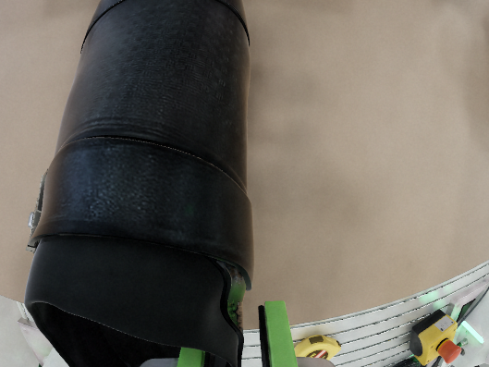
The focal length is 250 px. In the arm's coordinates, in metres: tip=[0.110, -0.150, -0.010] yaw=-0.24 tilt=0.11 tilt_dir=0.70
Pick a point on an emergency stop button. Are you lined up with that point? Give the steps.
Emergency stop button: at (424, 336)
Going straight down, the gripper lands at: (234, 288)
Gap right in the image ≈ 0.334 m
Gap up in the image ≈ -0.259 m
Image right, in the arm's axes = (cos(yaw), sin(yaw)) = (cos(-0.24), sin(-0.24)) = (0.971, -0.238)
Image up, in the arm's axes = (-sin(yaw), cos(yaw)) = (0.238, 0.971)
Move = gap right × image right + gap up × image up = 0.334 × (0.971, -0.238) + (-0.259) × (0.238, 0.971) = (0.263, -0.331) m
Target = tip + move = (0.110, -0.150) + (0.263, -0.331) = (0.373, -0.481) m
Length of the move = √(0.263² + (-0.331)²) = 0.423 m
Lined up (within 0.02 m)? 0.423 ≥ 0.02, so no
